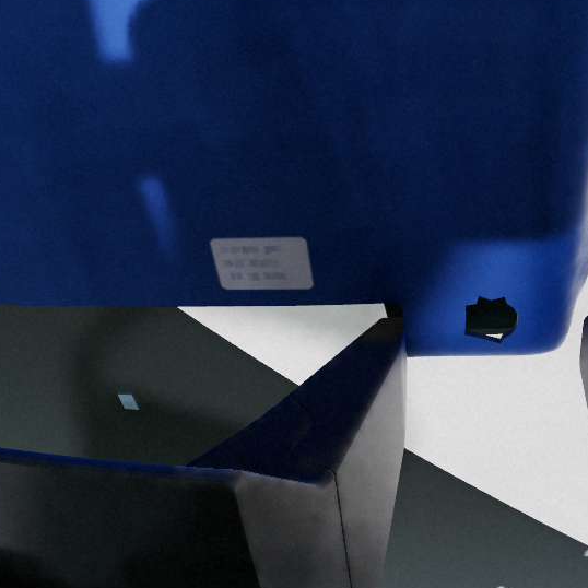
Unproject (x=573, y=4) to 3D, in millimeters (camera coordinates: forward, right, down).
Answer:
(67, 32, -34)

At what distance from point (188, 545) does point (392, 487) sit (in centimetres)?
5.6

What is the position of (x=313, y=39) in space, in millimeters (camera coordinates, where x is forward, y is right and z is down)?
(75, 1, -30)

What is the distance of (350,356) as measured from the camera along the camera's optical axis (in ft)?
0.300

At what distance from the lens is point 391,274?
0.096m

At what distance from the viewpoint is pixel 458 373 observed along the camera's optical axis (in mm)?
157

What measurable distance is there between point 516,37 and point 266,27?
0.099 feet

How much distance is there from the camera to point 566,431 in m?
0.168

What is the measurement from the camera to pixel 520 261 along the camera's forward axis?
9.1 centimetres

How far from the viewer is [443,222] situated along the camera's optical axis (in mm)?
89

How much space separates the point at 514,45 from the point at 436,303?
0.042 meters

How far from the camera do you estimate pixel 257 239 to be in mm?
96

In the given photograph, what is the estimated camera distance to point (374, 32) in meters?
0.073

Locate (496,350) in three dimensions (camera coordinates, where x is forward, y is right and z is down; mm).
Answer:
(105, 33, 10)

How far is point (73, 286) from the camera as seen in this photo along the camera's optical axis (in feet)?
0.358

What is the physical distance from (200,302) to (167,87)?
37 mm
